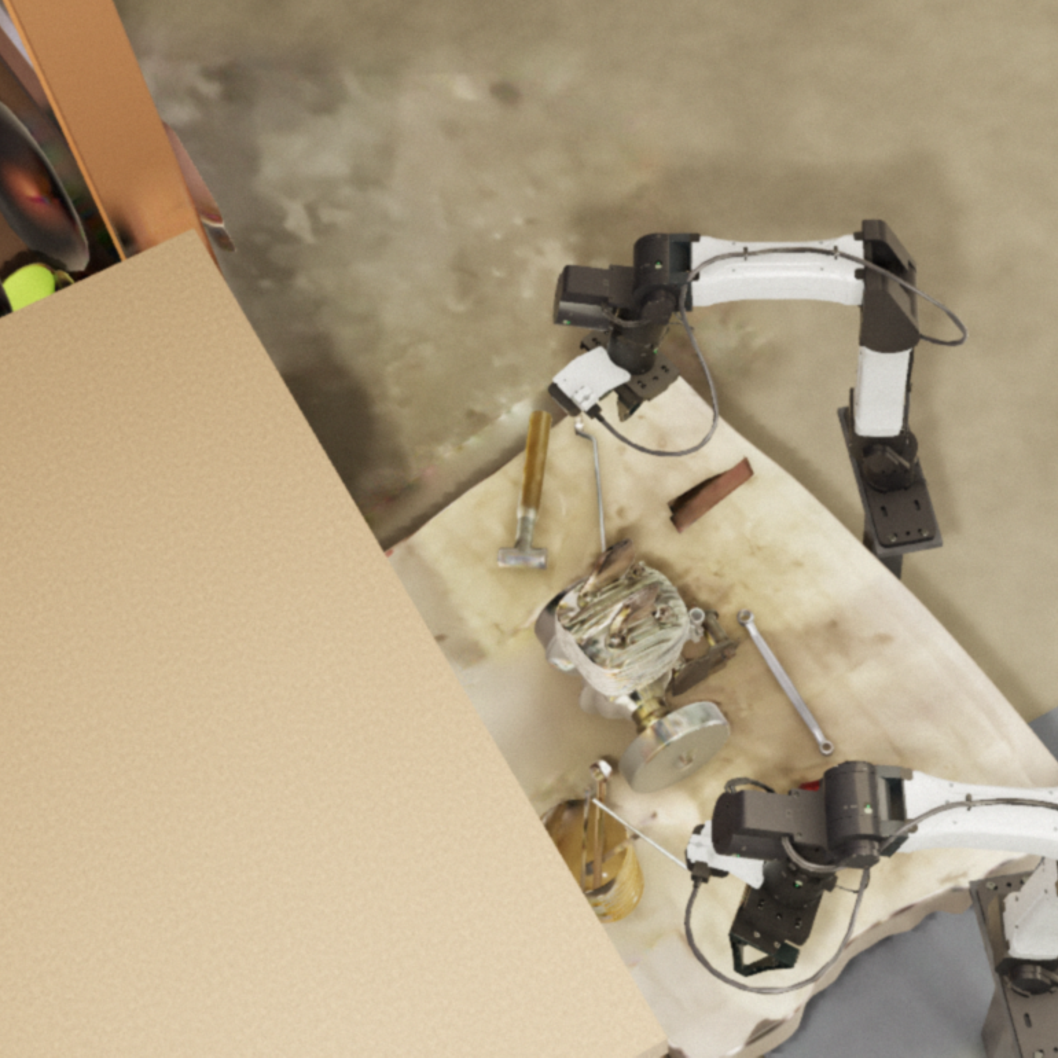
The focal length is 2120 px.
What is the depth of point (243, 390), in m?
1.975
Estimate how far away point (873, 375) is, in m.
2.363
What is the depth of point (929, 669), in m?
2.460
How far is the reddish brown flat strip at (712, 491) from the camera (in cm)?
275.4
